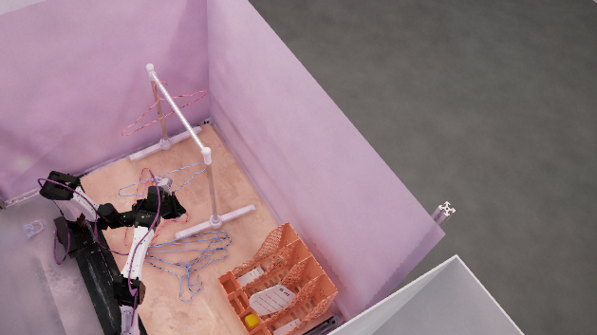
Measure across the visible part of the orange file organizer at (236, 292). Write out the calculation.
Actual size: about 33.8 cm
Edges: (254, 256), (301, 327)
Size in pixels = sqrt((301 - 254)^2 + (327 - 256)^2) = 85 px
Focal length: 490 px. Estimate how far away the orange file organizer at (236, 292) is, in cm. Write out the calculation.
Depth = focal length * actual size / size in pixels = 490 * 33.8 / 85 = 194.8 cm
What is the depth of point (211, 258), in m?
2.118
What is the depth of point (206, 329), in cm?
195.5
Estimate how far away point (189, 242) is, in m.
2.140
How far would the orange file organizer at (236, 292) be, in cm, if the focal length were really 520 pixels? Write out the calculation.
Depth = focal length * actual size / size in pixels = 520 * 33.8 / 85 = 206.8 cm
